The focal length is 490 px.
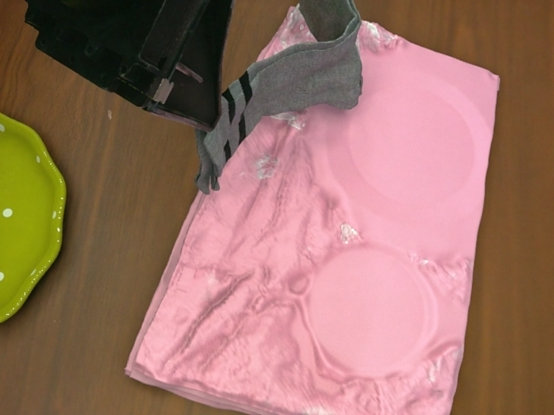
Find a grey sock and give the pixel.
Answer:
(280, 88)

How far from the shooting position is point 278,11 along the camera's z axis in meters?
0.475

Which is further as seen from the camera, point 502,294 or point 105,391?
point 502,294

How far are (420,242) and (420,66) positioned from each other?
0.172 m

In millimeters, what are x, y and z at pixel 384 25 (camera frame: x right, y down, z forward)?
(106, -181, 485)

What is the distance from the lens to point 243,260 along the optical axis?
385mm

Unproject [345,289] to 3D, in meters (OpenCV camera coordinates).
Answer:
(0.055, 0.065, 0.389)

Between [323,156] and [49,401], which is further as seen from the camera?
[323,156]

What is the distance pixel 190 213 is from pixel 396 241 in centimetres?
17.0

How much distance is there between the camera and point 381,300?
1.279 feet

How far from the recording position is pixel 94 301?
371 millimetres

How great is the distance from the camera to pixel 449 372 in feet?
1.218

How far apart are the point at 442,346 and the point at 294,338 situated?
0.379 ft

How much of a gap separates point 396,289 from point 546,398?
0.146m

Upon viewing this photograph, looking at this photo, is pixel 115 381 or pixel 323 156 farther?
pixel 323 156

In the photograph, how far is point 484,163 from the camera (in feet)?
1.436

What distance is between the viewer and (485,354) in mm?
395

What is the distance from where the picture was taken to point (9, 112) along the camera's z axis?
0.410 meters
